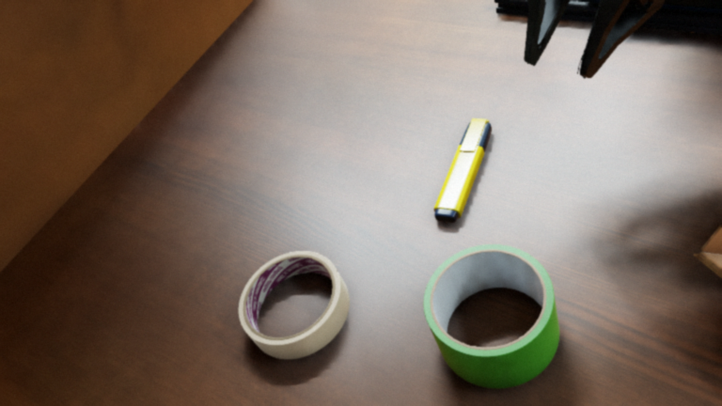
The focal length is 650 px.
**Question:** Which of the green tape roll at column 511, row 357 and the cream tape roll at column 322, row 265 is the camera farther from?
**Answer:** The cream tape roll.

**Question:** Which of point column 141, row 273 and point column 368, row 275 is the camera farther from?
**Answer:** Point column 141, row 273.

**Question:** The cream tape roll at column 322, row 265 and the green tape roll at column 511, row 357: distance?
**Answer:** Approx. 185 mm.

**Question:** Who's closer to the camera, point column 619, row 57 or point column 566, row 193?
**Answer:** Point column 566, row 193.

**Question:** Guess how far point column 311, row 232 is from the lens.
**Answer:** Approx. 602 mm.

